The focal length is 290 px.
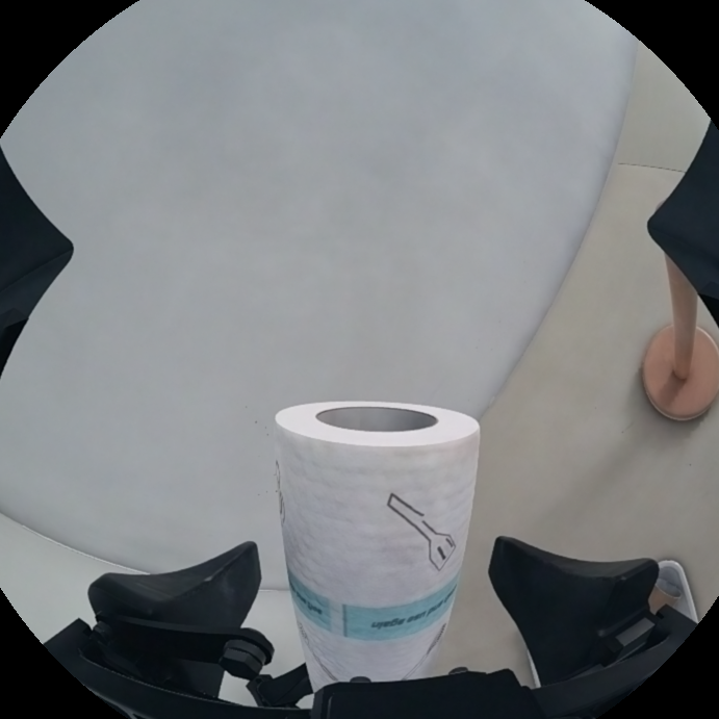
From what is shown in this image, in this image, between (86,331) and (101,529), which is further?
(101,529)

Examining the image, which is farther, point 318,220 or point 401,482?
point 318,220

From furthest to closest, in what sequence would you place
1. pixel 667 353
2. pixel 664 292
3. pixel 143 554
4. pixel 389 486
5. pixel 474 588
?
1. pixel 143 554
2. pixel 474 588
3. pixel 664 292
4. pixel 667 353
5. pixel 389 486

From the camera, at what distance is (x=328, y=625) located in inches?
3.09

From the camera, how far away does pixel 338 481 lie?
0.075 m

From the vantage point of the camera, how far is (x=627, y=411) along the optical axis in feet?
0.939

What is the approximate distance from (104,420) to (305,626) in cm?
41.9

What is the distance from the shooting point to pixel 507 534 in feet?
1.272

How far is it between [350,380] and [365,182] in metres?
0.253

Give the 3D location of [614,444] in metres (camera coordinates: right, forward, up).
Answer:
(0.359, 0.291, -0.119)

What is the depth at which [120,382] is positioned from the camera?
29.9cm

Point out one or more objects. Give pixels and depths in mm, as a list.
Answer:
- wooden paper towel holder (677, 364): 192 mm
- white paper towel roll (396, 489): 74 mm

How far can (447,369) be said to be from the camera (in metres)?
0.443

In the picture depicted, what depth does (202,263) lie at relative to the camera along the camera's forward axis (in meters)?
0.277

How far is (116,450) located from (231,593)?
439 millimetres

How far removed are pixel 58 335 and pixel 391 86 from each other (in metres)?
0.515

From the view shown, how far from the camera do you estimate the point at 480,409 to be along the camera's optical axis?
0.514 metres

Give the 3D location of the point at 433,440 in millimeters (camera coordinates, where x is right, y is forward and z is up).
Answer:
(21, 80, -23)
